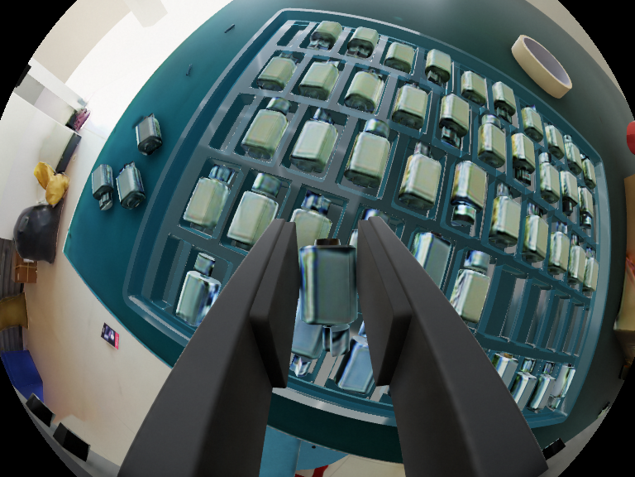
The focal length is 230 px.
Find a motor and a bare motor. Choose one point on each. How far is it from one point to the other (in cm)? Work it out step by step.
Motor: pixel (471, 287), depth ~ 9.8 cm
Bare motor: pixel (320, 298), depth ~ 7.1 cm
Gap across the image ~ 7.7 cm
Depth gap = 9.8 - 7.1 = 2.7 cm
Straight-line distance = sqrt(gap across the image**2 + depth gap**2) = sqrt(7.7**2 + 2.7**2) = 8.2 cm
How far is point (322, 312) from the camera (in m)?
0.071
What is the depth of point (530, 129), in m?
0.113
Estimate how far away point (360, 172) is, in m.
0.110
